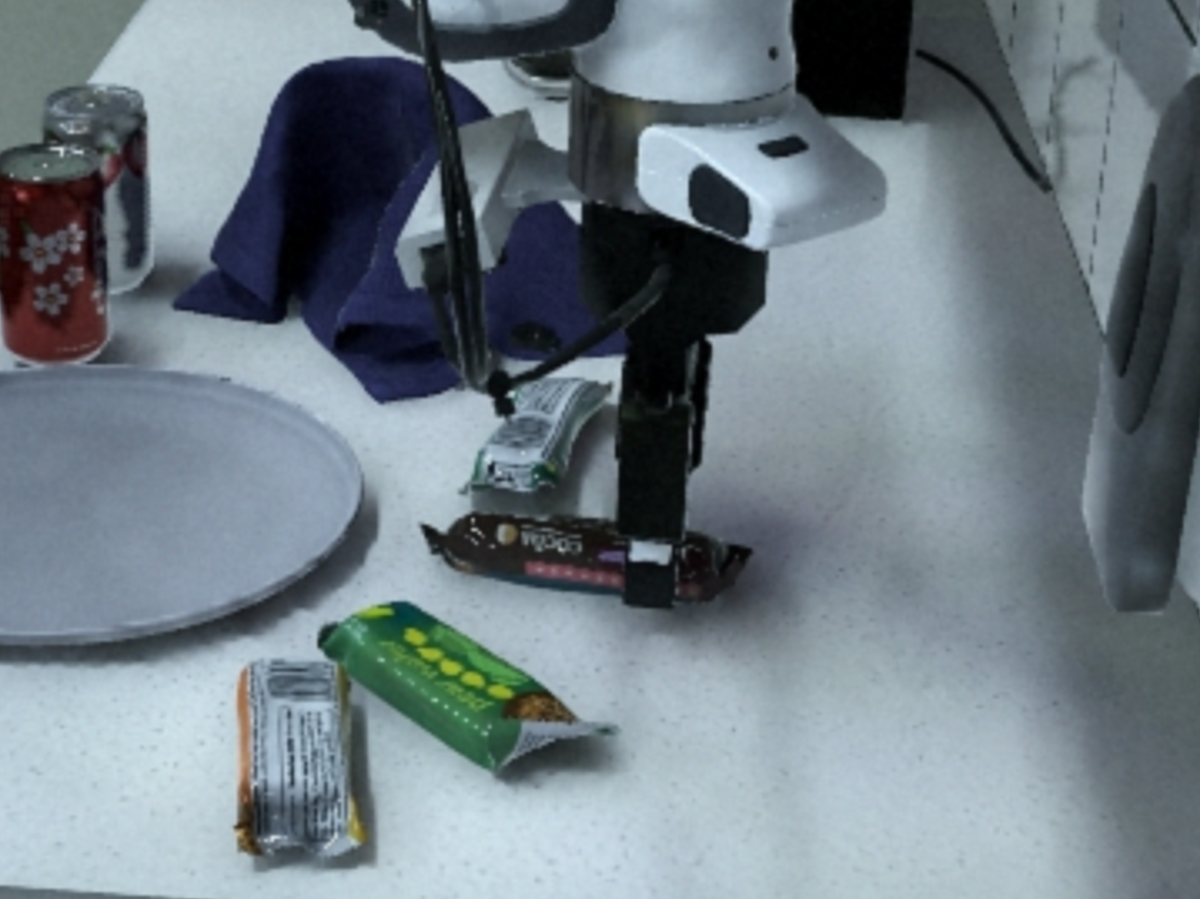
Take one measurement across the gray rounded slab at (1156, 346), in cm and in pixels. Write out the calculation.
Physical size ≈ 14.2 cm
Endpoints: (1121, 611), (1193, 74)
Apparent size = √((1193 - 1121)² + (611 - 74)²) = 542 px
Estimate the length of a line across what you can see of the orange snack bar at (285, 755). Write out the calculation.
Physical size ≈ 4.1 cm
Endpoints: (238, 755), (350, 757)
Apparent size = √((350 - 238)² + (757 - 755)²) = 112 px
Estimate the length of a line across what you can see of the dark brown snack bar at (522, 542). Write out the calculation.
Physical size ≈ 3.0 cm
Endpoints: (518, 584), (525, 514)
Apparent size = √((525 - 518)² + (584 - 514)²) = 70 px
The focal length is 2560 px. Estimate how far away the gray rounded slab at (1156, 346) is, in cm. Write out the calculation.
Depth = focal length × physical size / apparent size = 2560 × 14.2 / 542 = 67.1 cm
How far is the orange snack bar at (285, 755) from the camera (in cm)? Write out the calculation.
Depth = focal length × physical size / apparent size = 2560 × 4.1 / 112 = 93.7 cm
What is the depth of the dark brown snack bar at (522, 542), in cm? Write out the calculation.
Depth = focal length × physical size / apparent size = 2560 × 3.0 / 70 = 109.7 cm
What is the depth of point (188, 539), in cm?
113.2
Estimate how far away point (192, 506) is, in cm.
116.1
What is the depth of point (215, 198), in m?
1.538
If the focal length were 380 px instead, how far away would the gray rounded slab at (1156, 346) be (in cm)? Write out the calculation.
Depth = focal length × physical size / apparent size = 380 × 14.2 / 542 = 10.0 cm
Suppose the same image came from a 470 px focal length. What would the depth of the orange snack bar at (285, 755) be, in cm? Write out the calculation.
Depth = focal length × physical size / apparent size = 470 × 4.1 / 112 = 17.2 cm
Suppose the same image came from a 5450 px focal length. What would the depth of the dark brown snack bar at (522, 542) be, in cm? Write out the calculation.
Depth = focal length × physical size / apparent size = 5450 × 3.0 / 70 = 233.6 cm
